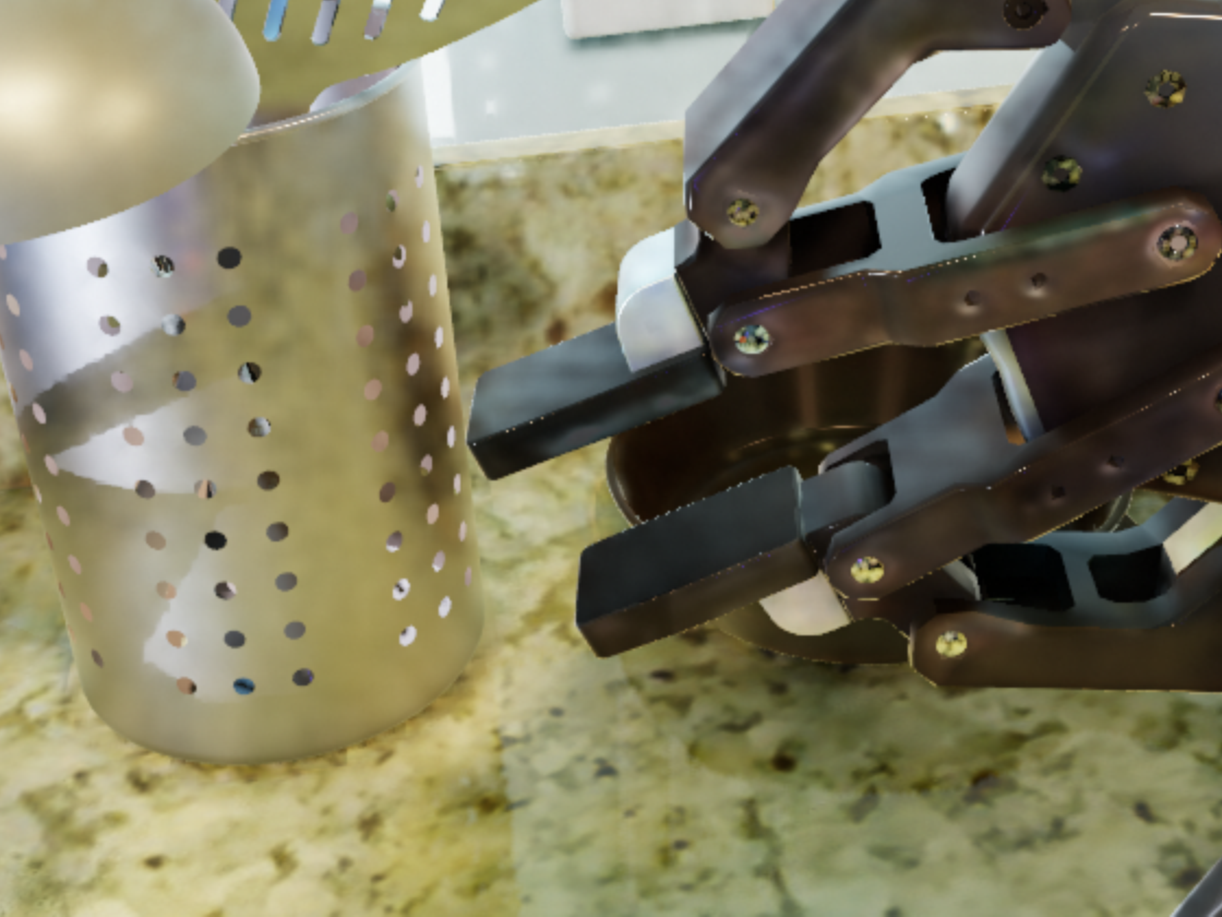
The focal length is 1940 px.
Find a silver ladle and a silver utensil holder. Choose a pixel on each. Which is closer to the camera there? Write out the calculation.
Silver ladle: at (88, 75), depth ~ 33.2 cm
Silver utensil holder: at (426, 601), depth ~ 52.2 cm
Comparison: 33.2 < 52.2
Answer: silver ladle
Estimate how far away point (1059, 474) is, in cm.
26.9
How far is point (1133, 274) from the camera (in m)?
0.25
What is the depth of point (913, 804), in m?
0.49
